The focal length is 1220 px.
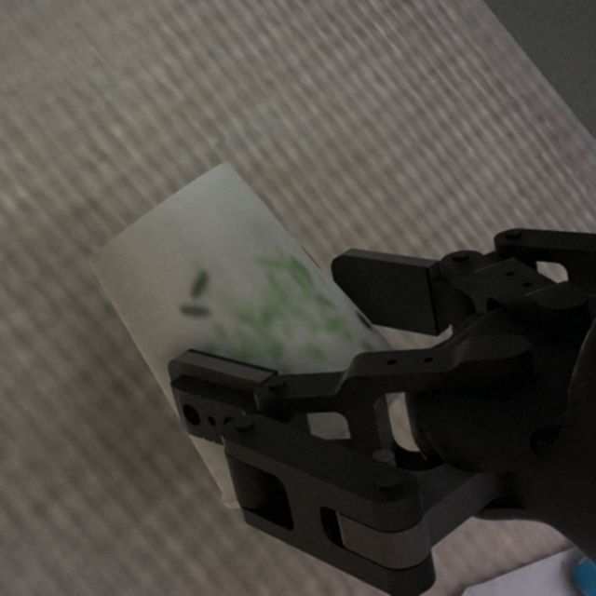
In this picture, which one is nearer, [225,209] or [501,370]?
[501,370]

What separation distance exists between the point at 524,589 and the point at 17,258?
22.5 centimetres

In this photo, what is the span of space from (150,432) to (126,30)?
0.16m

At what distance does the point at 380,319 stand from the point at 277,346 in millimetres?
49

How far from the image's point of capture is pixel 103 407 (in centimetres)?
40.6

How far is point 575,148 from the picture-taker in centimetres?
59.1

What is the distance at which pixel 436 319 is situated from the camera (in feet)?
1.18

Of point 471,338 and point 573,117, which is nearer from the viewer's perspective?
point 471,338

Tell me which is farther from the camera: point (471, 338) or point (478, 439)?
point (471, 338)

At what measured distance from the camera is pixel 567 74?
182.6 cm

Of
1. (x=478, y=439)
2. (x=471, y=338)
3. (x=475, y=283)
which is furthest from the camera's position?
(x=475, y=283)

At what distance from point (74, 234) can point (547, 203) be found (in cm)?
24.0

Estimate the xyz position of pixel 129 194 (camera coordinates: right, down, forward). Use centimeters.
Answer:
(-6.1, -3.8, 44.4)

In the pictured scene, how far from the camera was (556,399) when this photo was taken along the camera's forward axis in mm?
272

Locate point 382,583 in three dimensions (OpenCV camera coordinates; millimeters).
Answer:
(18, 61, 258)

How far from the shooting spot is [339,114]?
51.5 centimetres

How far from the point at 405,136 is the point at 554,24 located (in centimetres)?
141.0

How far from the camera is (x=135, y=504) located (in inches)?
15.73

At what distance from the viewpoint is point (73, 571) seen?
1.250 ft

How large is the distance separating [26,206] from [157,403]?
0.08 metres

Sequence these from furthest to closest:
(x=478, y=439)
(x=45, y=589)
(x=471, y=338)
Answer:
(x=45, y=589) → (x=471, y=338) → (x=478, y=439)

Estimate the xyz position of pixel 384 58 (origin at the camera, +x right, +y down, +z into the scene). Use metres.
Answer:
(0.038, -0.107, 0.543)

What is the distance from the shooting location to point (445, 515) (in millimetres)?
259
